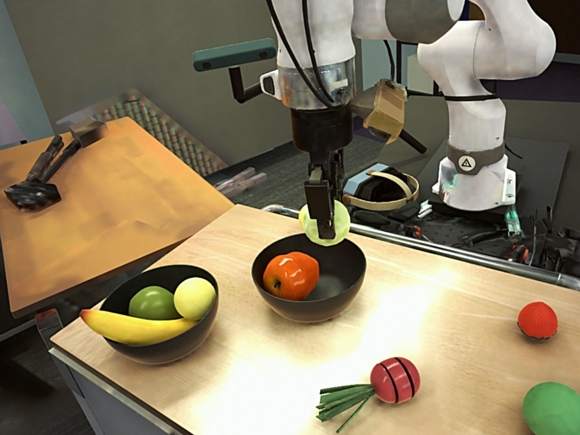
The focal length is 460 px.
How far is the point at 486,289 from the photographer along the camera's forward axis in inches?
27.01

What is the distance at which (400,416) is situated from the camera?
527 mm

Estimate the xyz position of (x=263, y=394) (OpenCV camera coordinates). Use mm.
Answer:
(-33, 221, 575)

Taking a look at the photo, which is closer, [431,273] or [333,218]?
[333,218]

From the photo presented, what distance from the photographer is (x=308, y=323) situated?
2.202ft

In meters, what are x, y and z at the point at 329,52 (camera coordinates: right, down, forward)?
(0.041, -0.172, 0.480)

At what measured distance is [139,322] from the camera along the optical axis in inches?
23.63

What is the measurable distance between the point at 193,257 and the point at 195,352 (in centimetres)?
23.7

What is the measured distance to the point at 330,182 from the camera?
569mm

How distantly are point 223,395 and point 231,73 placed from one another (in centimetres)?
67.8

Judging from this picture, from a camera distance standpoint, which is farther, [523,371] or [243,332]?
[243,332]

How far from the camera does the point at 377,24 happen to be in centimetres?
50.6

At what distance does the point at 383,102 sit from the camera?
19.93 inches

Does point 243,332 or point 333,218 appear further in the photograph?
point 243,332

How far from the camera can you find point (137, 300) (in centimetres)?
66.4

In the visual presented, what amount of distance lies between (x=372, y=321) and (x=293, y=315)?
0.116m

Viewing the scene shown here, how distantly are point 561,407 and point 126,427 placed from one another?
1.856ft
